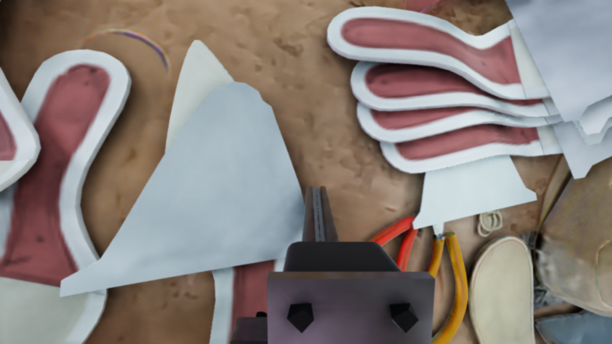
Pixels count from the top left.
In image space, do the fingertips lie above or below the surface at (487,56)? below
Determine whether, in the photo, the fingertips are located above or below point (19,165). below
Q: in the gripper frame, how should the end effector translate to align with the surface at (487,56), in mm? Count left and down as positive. -147, -92
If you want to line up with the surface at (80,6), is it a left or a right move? left
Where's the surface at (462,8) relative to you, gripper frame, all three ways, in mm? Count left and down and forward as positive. -142, -133, 127
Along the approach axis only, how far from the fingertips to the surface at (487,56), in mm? 79
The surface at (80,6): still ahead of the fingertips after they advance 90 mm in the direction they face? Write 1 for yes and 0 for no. 0
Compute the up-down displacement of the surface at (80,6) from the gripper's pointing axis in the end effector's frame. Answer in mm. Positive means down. -123
